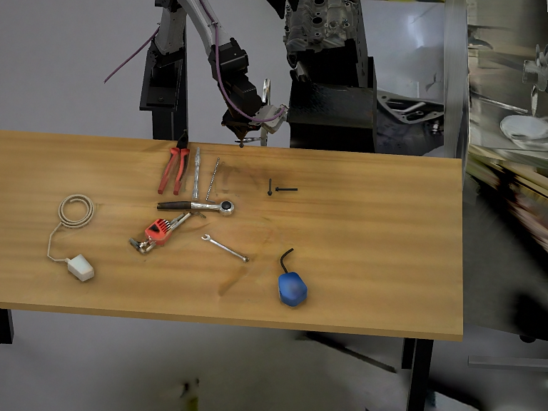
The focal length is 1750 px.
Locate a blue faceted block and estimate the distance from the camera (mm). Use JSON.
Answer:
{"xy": [288, 288], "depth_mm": 4120}

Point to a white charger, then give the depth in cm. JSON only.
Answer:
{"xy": [82, 267], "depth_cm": 415.6}

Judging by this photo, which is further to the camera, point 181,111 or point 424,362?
point 181,111

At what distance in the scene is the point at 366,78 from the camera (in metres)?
4.961

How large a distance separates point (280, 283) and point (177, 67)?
81.7 centimetres

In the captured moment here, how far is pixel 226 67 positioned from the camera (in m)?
4.184

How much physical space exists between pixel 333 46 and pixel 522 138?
1.777 feet

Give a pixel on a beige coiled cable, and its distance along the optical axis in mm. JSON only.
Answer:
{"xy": [78, 195], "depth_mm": 4339}

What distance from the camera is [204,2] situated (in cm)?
423.2

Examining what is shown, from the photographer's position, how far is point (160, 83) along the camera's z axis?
4.613m

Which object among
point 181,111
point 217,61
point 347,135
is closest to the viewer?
point 217,61

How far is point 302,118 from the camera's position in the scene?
176.03 inches

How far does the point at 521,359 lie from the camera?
193.87 inches

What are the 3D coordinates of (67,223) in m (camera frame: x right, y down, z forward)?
(-0.506, 0.045, 4.279)

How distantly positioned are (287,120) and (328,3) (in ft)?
1.232

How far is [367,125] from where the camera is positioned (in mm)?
4463

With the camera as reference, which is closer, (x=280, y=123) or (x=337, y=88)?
(x=280, y=123)

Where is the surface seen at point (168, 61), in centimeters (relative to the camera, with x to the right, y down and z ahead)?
(-27.3, -37.4, 452.9)

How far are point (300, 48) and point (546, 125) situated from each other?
663mm

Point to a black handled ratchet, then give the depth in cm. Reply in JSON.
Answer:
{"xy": [228, 205], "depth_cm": 431.1}

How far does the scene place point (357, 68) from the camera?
15.392ft
